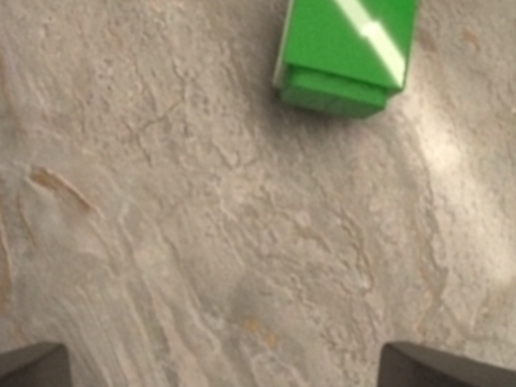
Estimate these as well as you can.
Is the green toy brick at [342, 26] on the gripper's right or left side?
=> Right.
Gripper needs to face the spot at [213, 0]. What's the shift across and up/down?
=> 0.1in to the left, 3.3in up.
